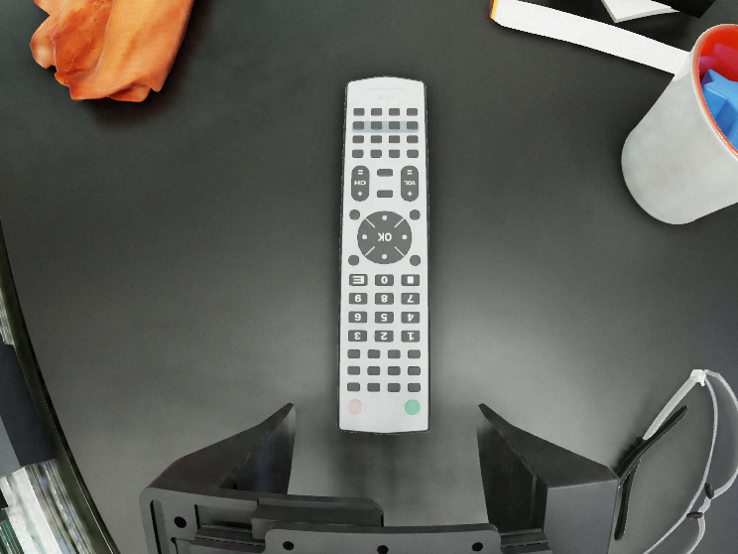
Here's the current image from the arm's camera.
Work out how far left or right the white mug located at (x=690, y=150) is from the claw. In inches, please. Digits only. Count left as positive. -6.0
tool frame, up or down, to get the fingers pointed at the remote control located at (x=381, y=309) up
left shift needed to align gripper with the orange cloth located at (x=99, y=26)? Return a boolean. True
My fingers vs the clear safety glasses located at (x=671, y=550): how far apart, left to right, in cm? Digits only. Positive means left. -17.0
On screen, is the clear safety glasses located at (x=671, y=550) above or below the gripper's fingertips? Below
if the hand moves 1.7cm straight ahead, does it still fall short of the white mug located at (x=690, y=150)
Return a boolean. True
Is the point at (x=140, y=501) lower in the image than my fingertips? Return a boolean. True
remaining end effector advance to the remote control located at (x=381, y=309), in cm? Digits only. 7.4
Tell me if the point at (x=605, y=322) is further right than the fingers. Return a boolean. True
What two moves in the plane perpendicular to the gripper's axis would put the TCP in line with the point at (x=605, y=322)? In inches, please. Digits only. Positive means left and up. (-5.1, 0.9)
